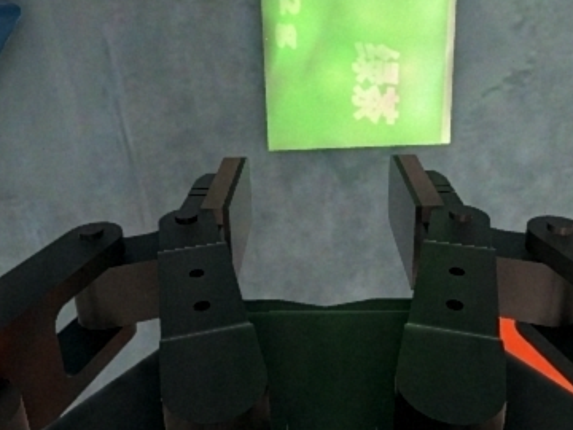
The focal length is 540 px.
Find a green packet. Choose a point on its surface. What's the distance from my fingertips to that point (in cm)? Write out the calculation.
Where the fingertips would meet: pixel (320, 193), depth ≈ 15.6 cm
Green packet: pixel (344, 67), depth ≈ 24.6 cm
Forward = object depth - fingertip depth = 24.6 - 15.6 = 9.0 cm
Right of the fingertips ≈ 1.5 cm
Down from the fingertips ≈ -4.9 cm
Straight-line distance = √(forward² + right² + down²) = √(9.0² + 1.5² + (-4.9)²) = 10.4 cm
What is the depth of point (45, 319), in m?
0.092
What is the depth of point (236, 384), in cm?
6.1
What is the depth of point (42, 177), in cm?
26.9
